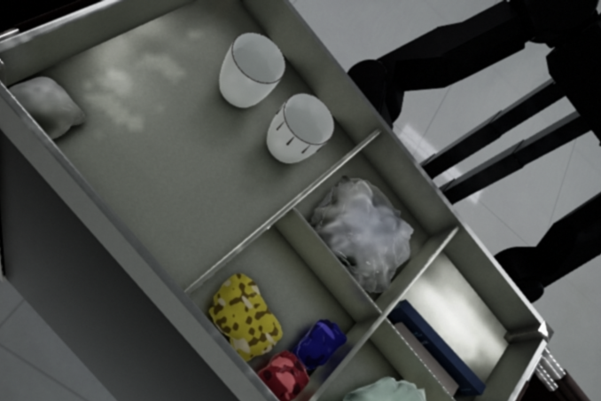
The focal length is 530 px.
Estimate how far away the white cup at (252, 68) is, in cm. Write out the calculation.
Physical span ≈ 10.2 cm
Edges: (234, 105), (268, 38)
Apparent span = sqrt((268 - 234)^2 + (105 - 38)^2) = 75 px
Distance from the camera = focal length * physical span / apparent span = 530 * 10.2 / 75 = 72.1 cm
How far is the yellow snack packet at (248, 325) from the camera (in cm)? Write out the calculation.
Physical span ≈ 10.1 cm
Edges: (223, 283), (264, 353)
Apparent span = sqrt((264 - 223)^2 + (353 - 283)^2) = 81 px
Distance from the camera = focal length * physical span / apparent span = 530 * 10.1 / 81 = 66.1 cm
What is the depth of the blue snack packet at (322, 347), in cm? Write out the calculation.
Physical span ≈ 4.4 cm
Edges: (307, 332), (331, 356)
Apparent span = sqrt((331 - 307)^2 + (356 - 332)^2) = 34 px
Distance from the camera = focal length * physical span / apparent span = 530 * 4.4 / 34 = 68.6 cm
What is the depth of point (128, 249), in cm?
58.4
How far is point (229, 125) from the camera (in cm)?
75.7
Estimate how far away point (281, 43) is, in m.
0.832
